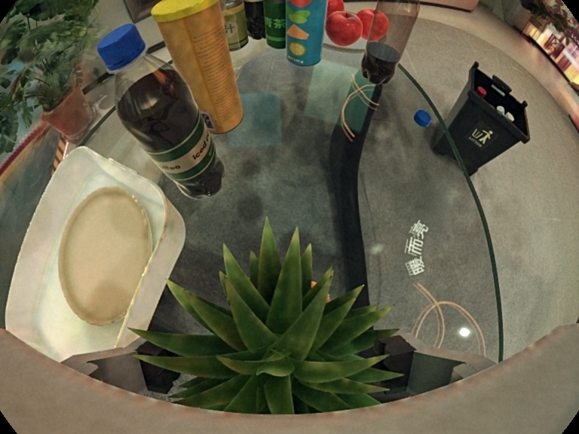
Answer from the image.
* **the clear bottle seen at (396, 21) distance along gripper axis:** 5.1 in.
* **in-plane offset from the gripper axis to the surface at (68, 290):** Left: 12.7 in; down: 1.8 in.
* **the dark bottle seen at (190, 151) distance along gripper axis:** 4.3 in.
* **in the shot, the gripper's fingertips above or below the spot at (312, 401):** Above.
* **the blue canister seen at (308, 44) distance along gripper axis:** 9.0 in.
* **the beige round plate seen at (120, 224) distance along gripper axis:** 7.8 in.
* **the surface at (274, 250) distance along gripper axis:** 0.4 in.
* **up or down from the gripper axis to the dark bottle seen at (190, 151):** Up.
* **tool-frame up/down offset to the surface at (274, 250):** Up: 1.7 in.
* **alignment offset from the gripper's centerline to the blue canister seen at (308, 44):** Right: 1.6 in; up: 14.2 in.
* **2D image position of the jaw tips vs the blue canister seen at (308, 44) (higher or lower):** Lower.
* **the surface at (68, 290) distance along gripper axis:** 6.5 in.
